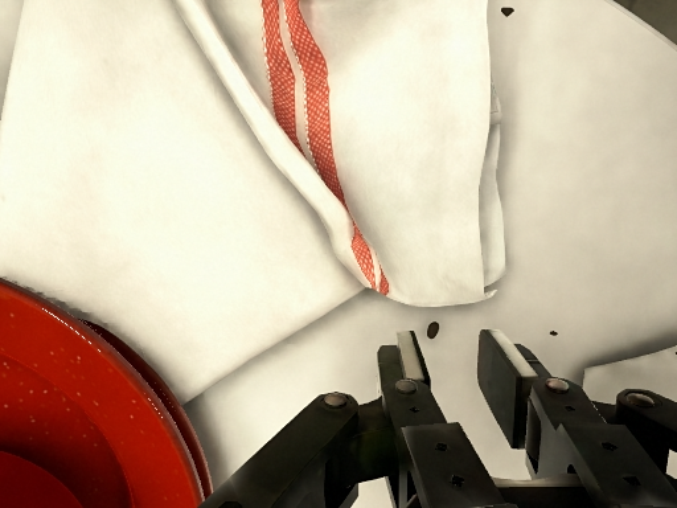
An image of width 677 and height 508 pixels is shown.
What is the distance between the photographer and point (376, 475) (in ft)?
0.376

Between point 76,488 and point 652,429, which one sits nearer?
point 652,429

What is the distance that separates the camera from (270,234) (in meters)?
0.196

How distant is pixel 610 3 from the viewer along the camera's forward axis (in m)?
0.193

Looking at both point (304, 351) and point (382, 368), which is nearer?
point (382, 368)

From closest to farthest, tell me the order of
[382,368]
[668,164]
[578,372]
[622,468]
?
[622,468] < [382,368] < [668,164] < [578,372]

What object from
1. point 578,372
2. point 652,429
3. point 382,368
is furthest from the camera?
point 578,372

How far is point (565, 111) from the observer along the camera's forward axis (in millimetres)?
203

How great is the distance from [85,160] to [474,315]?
0.587ft

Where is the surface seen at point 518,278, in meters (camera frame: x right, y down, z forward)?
(0.084, 0.011, 0.220)

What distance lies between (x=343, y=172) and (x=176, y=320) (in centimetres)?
9.7

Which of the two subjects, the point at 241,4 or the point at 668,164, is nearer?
the point at 241,4

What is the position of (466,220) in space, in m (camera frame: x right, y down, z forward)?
(0.054, -0.014, 0.201)

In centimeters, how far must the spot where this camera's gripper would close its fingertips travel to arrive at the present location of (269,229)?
8.6

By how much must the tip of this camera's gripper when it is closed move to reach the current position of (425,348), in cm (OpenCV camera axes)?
(0.5, 1.0, 6.3)

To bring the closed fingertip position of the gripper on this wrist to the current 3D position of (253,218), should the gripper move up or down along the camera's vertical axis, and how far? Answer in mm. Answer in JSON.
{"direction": "up", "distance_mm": 50}

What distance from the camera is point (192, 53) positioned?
175mm

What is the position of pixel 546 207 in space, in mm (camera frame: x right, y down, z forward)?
(94, -21, 212)

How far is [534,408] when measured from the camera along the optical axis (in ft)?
0.389

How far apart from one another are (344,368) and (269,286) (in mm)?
60

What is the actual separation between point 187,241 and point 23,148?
0.224 feet

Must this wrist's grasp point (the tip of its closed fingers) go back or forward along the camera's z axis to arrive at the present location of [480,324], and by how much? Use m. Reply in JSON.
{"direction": "forward", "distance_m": 0.060}

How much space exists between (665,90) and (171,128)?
20.6 centimetres

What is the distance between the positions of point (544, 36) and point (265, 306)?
0.163 metres

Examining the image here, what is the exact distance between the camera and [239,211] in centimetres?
19.2

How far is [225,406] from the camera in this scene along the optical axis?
0.773 ft

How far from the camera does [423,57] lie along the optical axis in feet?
0.581
